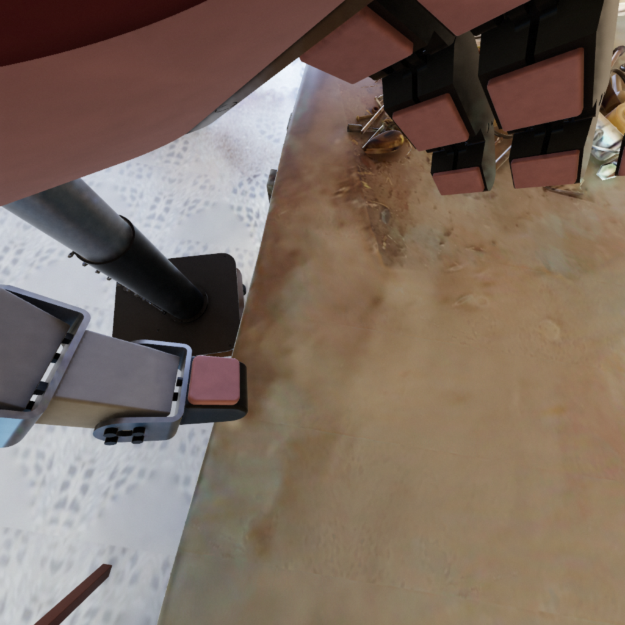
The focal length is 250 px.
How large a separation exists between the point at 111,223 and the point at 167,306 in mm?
452

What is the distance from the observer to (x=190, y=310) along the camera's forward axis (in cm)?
116.5

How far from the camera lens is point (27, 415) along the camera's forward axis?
69 mm

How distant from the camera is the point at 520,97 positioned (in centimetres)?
8.9

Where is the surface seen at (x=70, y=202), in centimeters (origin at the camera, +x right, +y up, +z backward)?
(-52.0, 23.5, -54.5)

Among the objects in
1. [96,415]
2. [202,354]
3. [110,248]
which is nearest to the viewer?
[96,415]

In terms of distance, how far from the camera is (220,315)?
4.115 ft

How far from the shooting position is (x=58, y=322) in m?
0.090

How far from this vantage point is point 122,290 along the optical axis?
126.8 centimetres

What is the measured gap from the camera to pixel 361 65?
3.15 inches

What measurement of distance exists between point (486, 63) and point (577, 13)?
2.1cm

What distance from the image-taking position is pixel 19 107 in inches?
0.51

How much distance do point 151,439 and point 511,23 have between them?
18.8cm

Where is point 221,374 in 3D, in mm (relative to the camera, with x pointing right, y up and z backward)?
(-40, -27, -112)

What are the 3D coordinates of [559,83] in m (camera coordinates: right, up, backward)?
(0.079, 0.073, -0.081)

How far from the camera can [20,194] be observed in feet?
0.111

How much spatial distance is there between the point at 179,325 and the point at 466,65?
1.343 metres

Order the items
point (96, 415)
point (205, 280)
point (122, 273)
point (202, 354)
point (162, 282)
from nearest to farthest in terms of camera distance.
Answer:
point (96, 415)
point (122, 273)
point (162, 282)
point (202, 354)
point (205, 280)

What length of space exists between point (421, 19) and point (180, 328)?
4.406 feet

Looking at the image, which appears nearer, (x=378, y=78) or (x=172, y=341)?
(x=378, y=78)

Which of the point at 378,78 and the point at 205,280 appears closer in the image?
the point at 378,78

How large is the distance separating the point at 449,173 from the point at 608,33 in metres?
0.065

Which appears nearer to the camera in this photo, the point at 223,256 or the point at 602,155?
the point at 602,155
